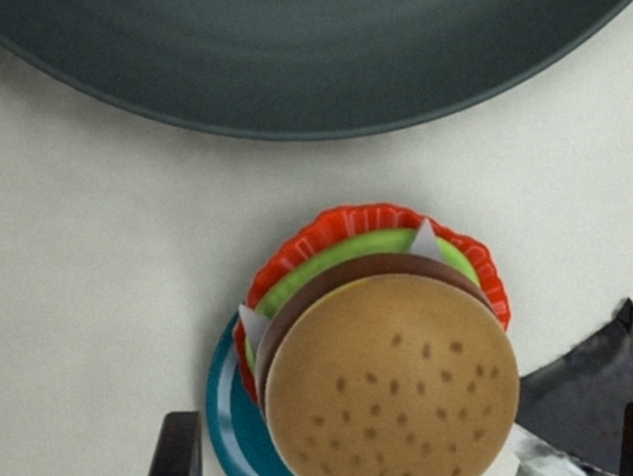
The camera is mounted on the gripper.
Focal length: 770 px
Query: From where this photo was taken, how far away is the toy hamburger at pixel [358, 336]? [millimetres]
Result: 175 millimetres
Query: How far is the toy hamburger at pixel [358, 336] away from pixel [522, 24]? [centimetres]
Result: 10.4 centimetres
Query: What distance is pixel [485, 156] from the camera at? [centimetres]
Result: 24.2 centimetres
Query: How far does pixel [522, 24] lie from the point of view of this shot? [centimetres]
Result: 21.5 centimetres
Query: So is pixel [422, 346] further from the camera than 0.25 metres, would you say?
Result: No
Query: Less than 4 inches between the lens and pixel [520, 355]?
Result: No
